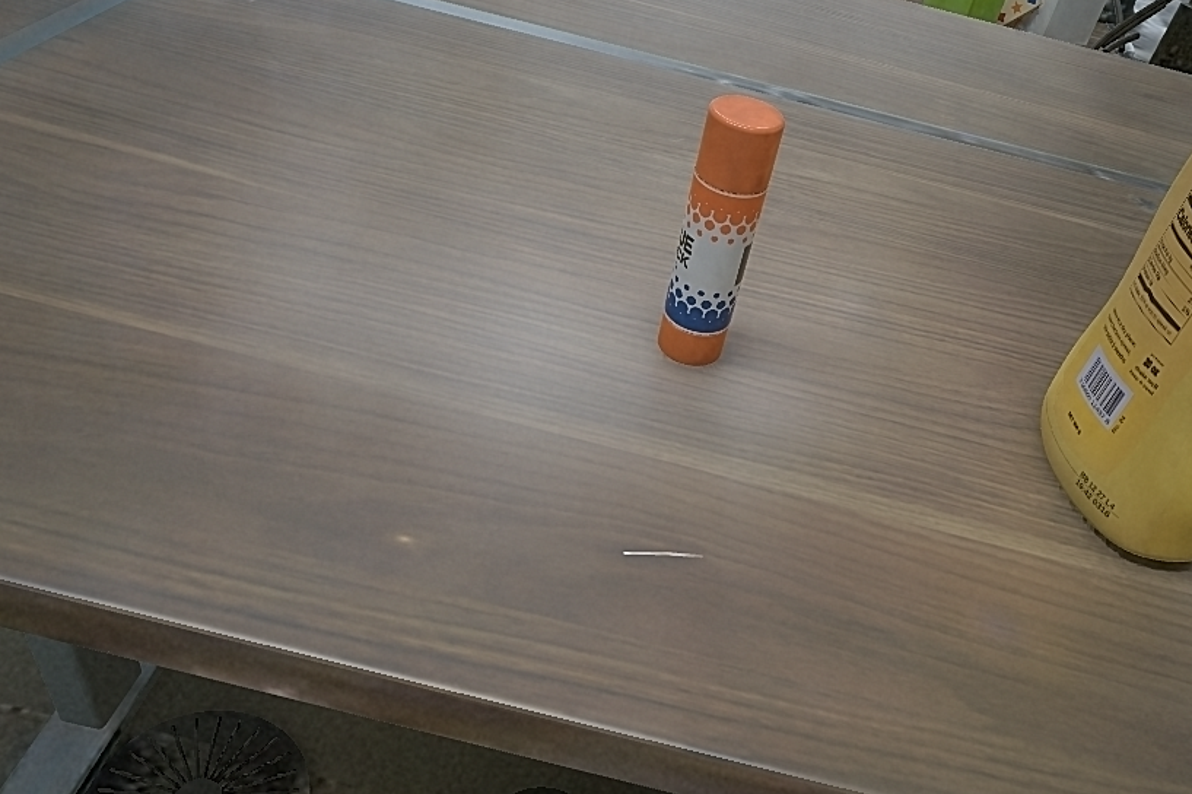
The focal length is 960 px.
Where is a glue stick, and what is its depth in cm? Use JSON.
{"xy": [722, 215], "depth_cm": 34.4}
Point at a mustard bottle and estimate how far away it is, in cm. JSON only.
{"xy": [1132, 412], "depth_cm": 34.1}
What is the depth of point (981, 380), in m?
0.424
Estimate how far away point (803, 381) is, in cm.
39.8
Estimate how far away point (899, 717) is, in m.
0.285
